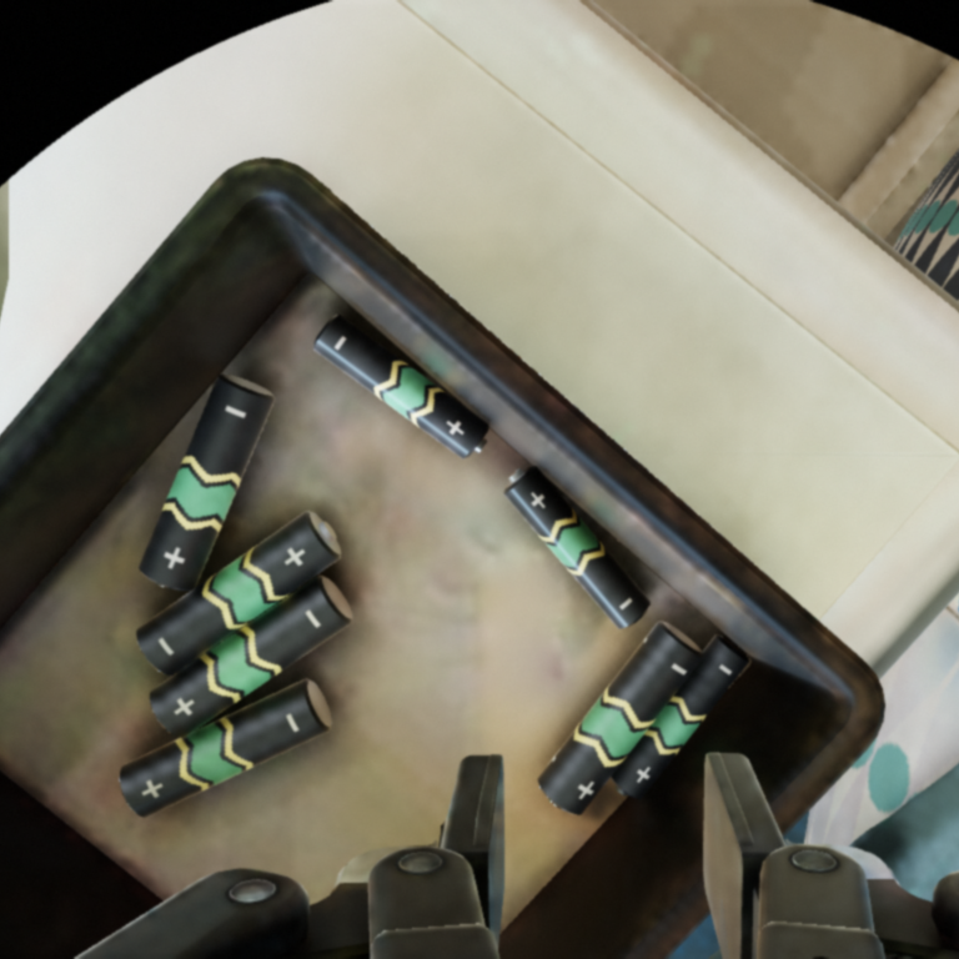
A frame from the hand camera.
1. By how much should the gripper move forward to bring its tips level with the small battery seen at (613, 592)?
9.0 centimeters
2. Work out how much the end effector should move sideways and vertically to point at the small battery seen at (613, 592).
right: 0.5 centimeters, then up: 1.4 centimeters
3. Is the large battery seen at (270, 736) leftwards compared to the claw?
yes
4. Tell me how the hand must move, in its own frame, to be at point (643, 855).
right: 1.1 centimeters, then down: 4.3 centimeters, then forward: 7.9 centimeters
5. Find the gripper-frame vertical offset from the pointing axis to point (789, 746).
down: 1.4 centimeters
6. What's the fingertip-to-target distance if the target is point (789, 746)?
8.1 centimeters
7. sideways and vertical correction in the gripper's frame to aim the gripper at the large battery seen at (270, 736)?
left: 7.2 centimeters, then down: 1.7 centimeters
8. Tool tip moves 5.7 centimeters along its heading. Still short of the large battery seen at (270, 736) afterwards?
yes
